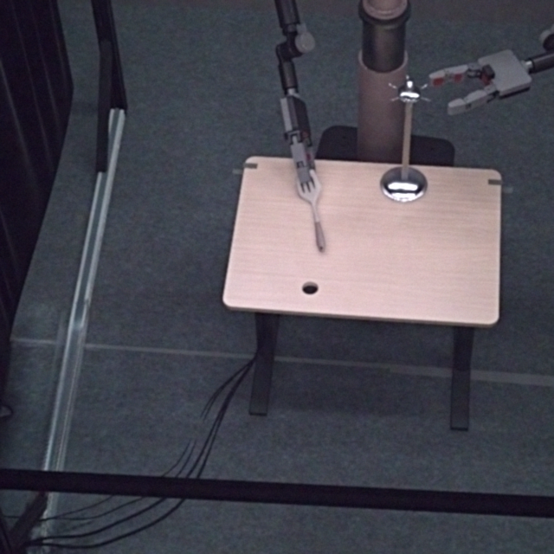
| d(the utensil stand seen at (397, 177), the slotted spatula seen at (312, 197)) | 0.3 metres |
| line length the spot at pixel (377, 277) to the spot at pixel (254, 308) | 0.4 metres |
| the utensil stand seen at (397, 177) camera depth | 4.5 metres |
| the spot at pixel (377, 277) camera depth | 4.3 metres |
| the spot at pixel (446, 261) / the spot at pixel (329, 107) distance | 1.5 metres |
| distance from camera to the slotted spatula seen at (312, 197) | 4.5 metres |
